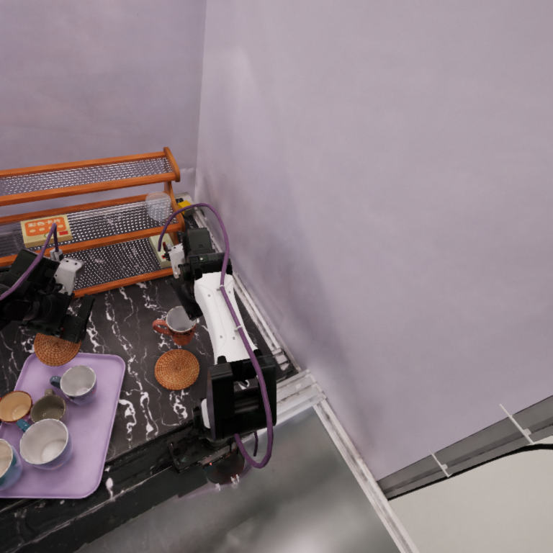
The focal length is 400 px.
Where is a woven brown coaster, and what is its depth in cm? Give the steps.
Position in the image: (170, 368)
Edges: (154, 370), (199, 370)
Size in pixels = 199 − 154 = 45 px
Actual size ≈ 10.9 cm
Depth = focal length × actual size / size in pixels = 400 × 10.9 / 45 = 96.9 cm
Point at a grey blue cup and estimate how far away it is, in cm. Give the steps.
Position in the image: (78, 383)
Edges: (65, 371), (95, 396)
Size in pixels = √((95 − 65)² + (396 − 371)²) = 39 px
Actual size ≈ 8.7 cm
Depth = focal length × actual size / size in pixels = 400 × 8.7 / 39 = 89.2 cm
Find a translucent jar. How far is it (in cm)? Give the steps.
Position in the image: (161, 207)
Edges: (158, 191), (158, 220)
Size in pixels = 220 − 191 = 29 px
Actual size ≈ 7.6 cm
Depth = focal length × actual size / size in pixels = 400 × 7.6 / 29 = 104.8 cm
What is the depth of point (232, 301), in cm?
63.4
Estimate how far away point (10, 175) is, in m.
0.878
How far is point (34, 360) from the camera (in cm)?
93.9
